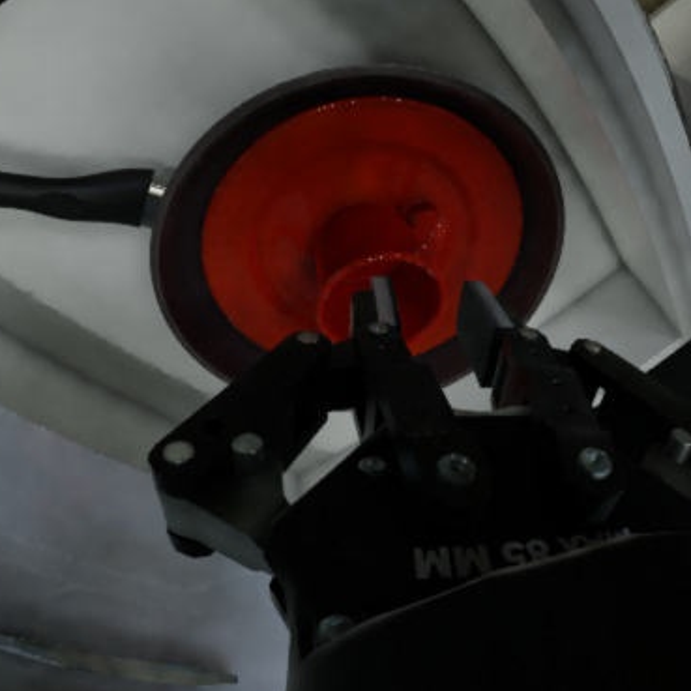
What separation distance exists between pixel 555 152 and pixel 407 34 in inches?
6.31

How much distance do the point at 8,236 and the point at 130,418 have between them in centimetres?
24.0

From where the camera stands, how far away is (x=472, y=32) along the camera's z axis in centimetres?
26.8

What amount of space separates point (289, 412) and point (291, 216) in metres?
0.27

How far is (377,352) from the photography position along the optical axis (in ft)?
0.38

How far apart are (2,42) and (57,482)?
1.013ft

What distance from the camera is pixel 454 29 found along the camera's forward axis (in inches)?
10.43

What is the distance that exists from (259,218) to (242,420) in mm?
277

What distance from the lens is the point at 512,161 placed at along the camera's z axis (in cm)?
32.3

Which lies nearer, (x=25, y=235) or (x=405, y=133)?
(x=405, y=133)

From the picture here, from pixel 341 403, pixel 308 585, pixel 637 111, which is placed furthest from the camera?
pixel 637 111

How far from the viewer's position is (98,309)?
1.310 ft

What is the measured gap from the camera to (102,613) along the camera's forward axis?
0.814ft

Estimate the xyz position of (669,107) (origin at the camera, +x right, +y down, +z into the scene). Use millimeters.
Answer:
(162, -110, 175)

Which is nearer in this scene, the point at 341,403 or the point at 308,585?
the point at 308,585

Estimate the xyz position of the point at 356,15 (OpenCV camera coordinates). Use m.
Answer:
(0.010, -0.209, 0.253)

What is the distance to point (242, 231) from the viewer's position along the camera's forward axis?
0.34 metres

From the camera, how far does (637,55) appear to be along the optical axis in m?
0.16

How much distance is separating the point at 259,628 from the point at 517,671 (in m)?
0.37

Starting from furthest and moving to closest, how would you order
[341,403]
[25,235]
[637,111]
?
[25,235]
[637,111]
[341,403]

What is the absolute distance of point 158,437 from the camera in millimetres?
505

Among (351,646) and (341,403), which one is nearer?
(351,646)

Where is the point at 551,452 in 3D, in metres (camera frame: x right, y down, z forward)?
(0.038, 0.020, 0.082)
